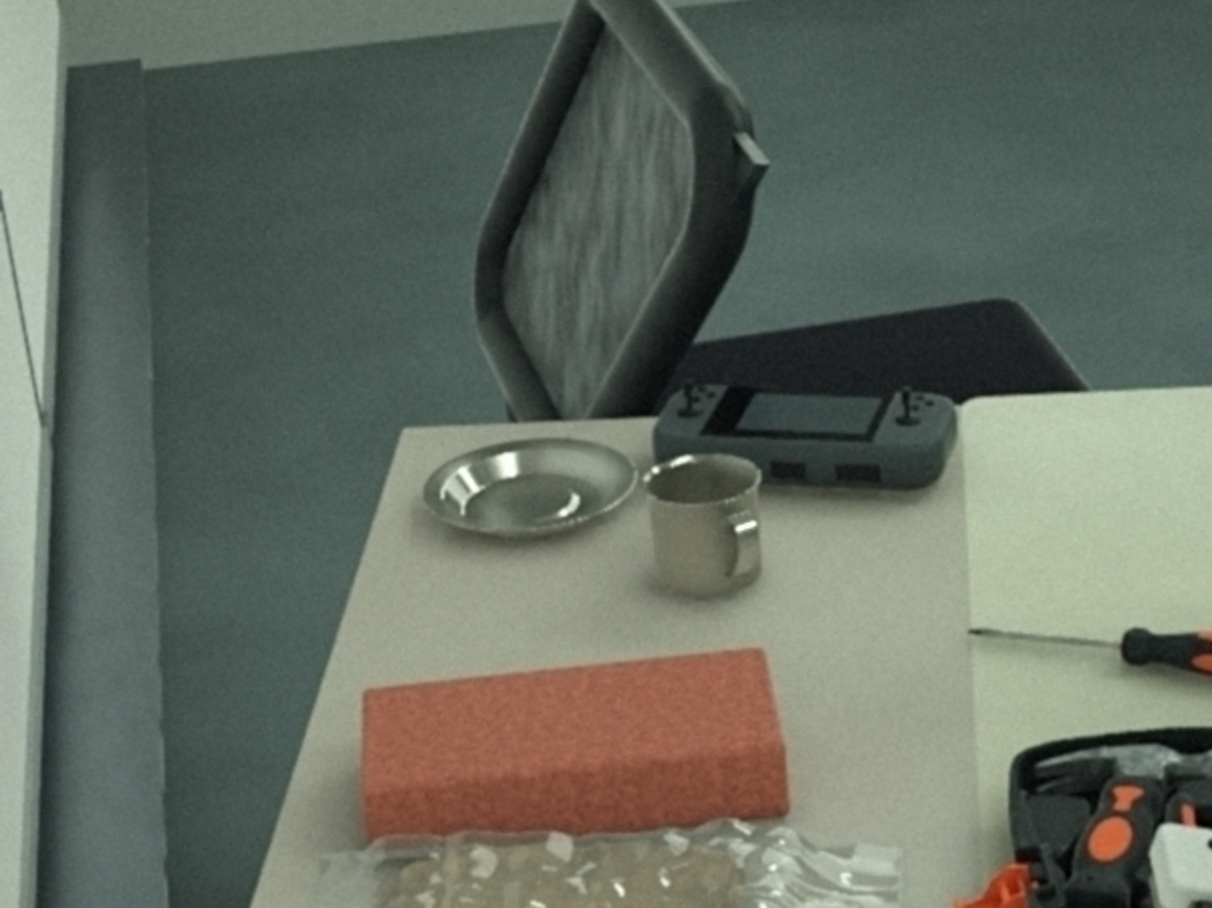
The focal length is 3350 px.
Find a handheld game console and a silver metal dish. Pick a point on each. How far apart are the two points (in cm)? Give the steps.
Handheld game console: pixel (918, 432), depth ≈ 211.0 cm
Silver metal dish: pixel (523, 469), depth ≈ 217.7 cm
Gap across the image ≈ 25.5 cm
Depth gap = 217.7 - 211.0 = 6.7 cm
Distance = √(gap across the image² + depth gap²) = √(25.5² + 6.7²) = 26.4 cm
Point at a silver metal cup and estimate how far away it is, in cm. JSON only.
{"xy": [700, 531], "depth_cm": 198.3}
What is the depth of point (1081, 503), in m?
2.09
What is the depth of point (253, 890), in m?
3.23
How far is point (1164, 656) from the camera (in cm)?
188.1
